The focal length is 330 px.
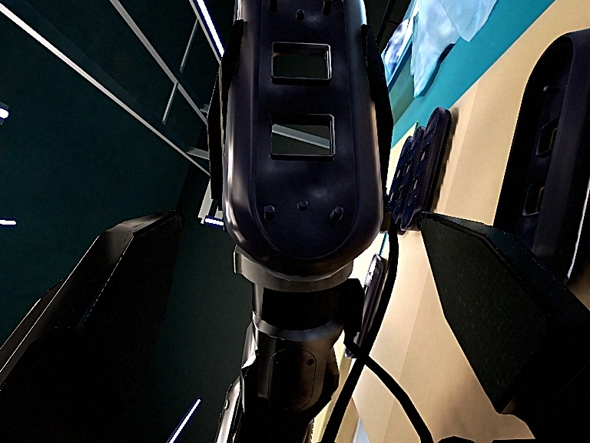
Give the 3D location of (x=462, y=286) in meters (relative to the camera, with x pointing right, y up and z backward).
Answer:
(0.041, -0.016, -0.081)

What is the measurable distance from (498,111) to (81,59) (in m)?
1.26

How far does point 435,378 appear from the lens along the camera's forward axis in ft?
0.82

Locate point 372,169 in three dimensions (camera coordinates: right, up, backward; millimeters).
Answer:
(30, 20, -127)

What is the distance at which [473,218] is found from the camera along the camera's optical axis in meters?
0.27

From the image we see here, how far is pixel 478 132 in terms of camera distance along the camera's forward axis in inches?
12.11

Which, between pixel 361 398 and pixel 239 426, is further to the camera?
pixel 361 398

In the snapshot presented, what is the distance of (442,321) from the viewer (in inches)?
10.44

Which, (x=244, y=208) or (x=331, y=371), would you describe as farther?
(x=331, y=371)

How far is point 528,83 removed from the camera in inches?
8.18

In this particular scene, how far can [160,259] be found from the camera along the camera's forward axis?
0.08 m

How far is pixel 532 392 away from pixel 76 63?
4.483 feet

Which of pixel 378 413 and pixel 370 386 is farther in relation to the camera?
pixel 370 386

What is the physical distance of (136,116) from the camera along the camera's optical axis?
1.51 metres

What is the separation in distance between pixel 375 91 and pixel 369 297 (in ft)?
1.19

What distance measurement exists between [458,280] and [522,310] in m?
0.02

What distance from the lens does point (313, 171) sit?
5.38 inches
